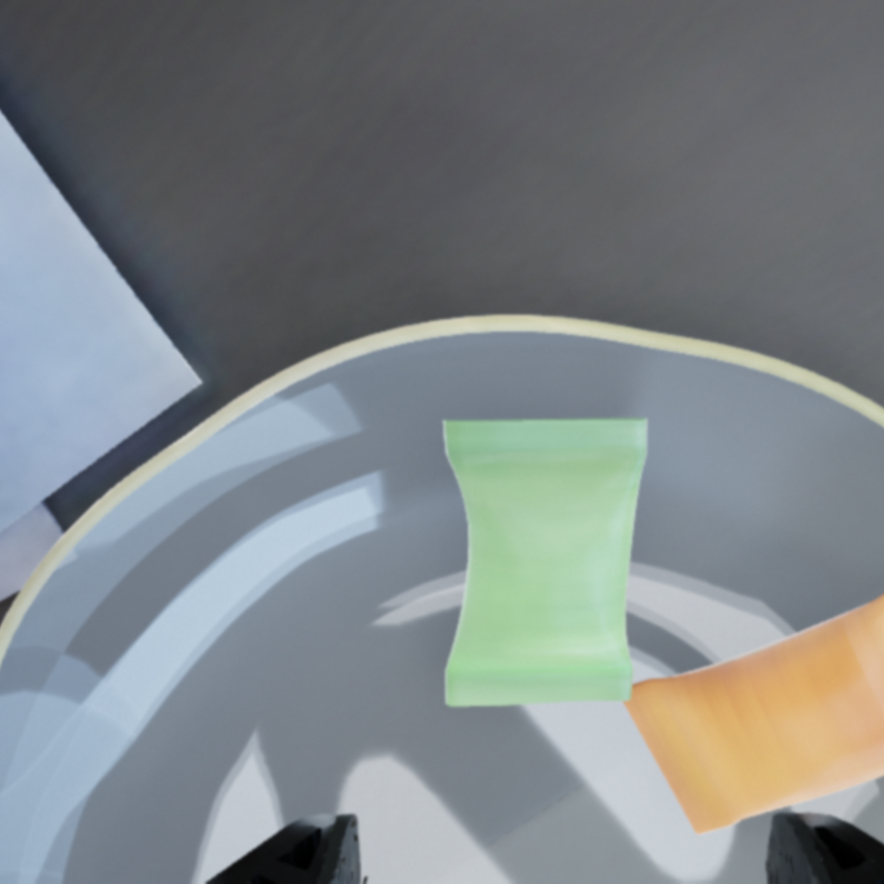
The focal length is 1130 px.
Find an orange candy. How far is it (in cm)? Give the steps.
Pixel: (783, 695)
Opposite edges: (786, 637), (842, 790)
Size in the image = √((842 - 786)² + (790 - 637)²) = 163 px
Physical size ≈ 2.2 cm
Depth = focal length · physical size / size in the image = 1130 · 2.2 / 163 = 15.3 cm
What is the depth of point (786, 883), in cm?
9.6
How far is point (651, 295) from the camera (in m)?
0.161
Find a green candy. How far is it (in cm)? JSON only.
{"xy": [565, 611], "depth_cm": 15.0}
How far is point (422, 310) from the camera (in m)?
0.161
